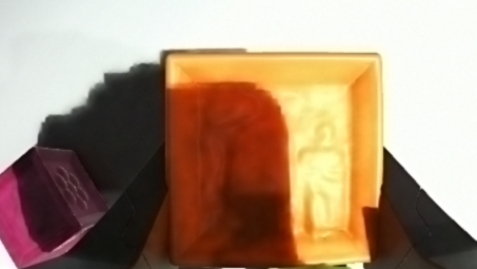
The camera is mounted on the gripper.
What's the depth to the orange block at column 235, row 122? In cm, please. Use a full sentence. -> The z-distance from the camera to the orange block at column 235, row 122 is 9.3 centimetres.
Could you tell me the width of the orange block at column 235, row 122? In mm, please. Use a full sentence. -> The span of the orange block at column 235, row 122 from edge to edge is 53 millimetres.
